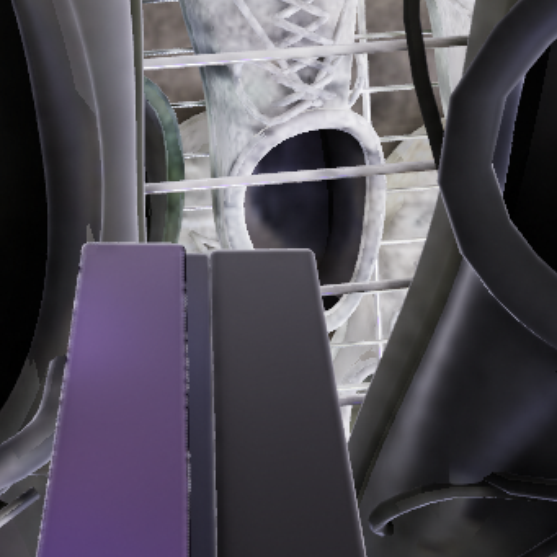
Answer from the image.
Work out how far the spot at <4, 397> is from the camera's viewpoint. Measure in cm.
~30.7cm

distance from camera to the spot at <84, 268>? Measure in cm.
~7.0cm

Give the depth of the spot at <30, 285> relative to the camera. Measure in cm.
~30.0cm

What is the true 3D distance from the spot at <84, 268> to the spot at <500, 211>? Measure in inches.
~8.2in

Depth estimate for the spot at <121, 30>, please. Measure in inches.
~10.7in

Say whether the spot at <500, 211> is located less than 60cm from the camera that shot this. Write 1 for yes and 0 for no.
1

